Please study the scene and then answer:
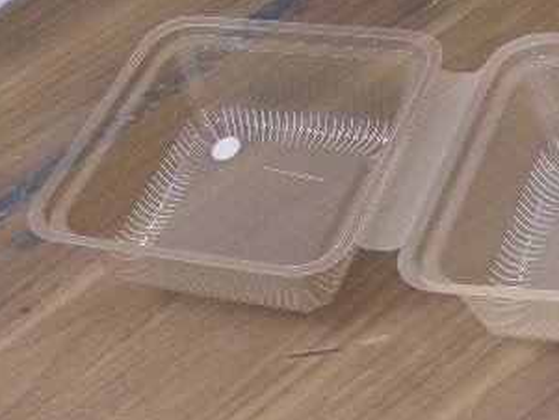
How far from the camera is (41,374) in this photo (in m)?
0.62

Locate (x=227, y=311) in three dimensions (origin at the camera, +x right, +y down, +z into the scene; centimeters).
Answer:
(-2.1, 4.0, 61.5)

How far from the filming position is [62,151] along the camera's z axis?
0.73 metres

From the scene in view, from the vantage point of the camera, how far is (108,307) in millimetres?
637

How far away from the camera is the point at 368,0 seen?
749mm

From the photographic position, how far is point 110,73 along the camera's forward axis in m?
0.77

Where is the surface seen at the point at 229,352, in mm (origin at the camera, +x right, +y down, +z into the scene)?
(-19, 54, 597)

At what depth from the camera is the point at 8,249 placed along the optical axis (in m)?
0.69

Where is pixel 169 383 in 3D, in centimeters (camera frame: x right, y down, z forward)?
(-4.2, 6.6, 59.4)

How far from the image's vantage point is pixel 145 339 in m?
0.62

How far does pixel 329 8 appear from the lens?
754 millimetres

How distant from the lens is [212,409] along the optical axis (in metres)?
0.58
